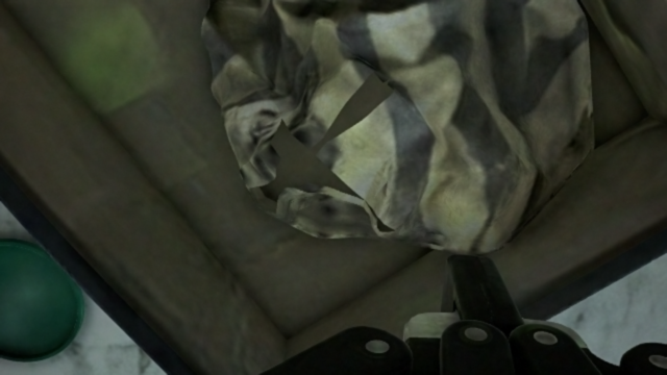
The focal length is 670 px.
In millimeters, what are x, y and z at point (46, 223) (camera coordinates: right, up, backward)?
(-131, -16, -306)

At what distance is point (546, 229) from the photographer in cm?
35.4

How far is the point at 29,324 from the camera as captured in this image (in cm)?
44.3

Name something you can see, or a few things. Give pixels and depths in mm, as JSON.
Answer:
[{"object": "striped cloth", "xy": [473, 68], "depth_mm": 333}]

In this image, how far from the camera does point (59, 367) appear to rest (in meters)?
0.455

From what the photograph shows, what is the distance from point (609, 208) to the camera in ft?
1.094

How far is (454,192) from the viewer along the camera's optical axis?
1.077ft

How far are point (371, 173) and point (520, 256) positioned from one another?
9.1cm

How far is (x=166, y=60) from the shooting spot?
385 mm

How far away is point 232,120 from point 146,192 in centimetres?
8.1

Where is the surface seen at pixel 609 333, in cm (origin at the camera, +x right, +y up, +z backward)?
(17.9, -9.5, -43.5)

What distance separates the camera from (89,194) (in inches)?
13.62

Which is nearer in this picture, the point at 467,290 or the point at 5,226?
the point at 467,290

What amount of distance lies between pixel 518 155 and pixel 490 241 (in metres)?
0.056

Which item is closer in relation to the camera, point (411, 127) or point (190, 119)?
point (411, 127)

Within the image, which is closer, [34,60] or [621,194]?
[621,194]

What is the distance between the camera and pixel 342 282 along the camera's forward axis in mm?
427
